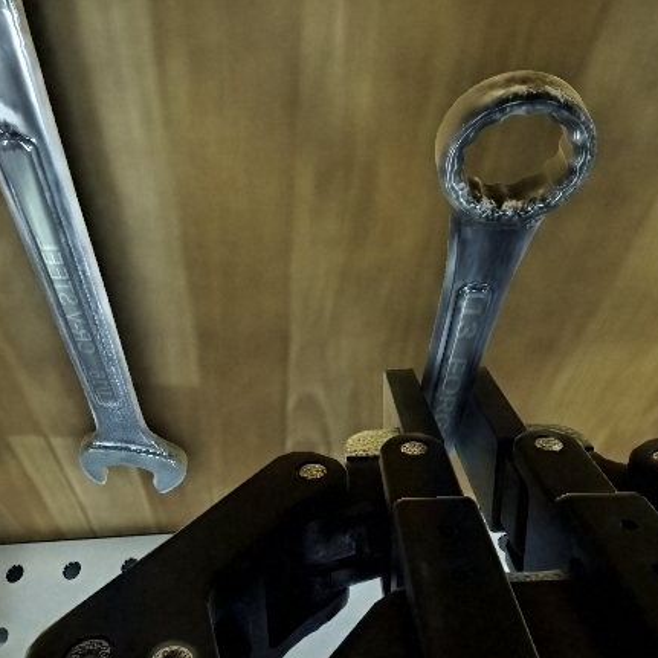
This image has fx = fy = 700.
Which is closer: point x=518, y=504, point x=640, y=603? point x=640, y=603
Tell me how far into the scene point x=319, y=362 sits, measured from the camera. 203 millimeters
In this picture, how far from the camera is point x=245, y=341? 195 millimeters
